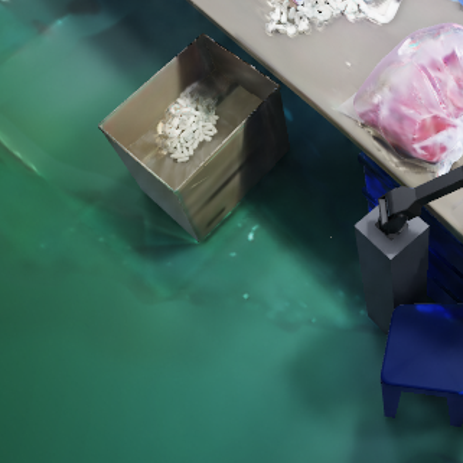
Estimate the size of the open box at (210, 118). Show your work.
Real span ~ 62.7 cm
Edges: (142, 190), (258, 70)
Span in the image = sqrt((258 - 142)**2 + (190 - 70)**2) = 167 px
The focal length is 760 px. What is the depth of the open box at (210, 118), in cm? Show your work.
Distance from the camera = focal length * real span / span in the image = 760 * 62.7 / 167 = 285.3 cm
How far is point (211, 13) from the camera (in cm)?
244.8
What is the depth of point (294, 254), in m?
2.78
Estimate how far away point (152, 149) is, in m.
2.82
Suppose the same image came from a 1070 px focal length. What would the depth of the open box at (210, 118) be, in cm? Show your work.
Distance from the camera = focal length * real span / span in the image = 1070 * 62.7 / 167 = 401.7 cm
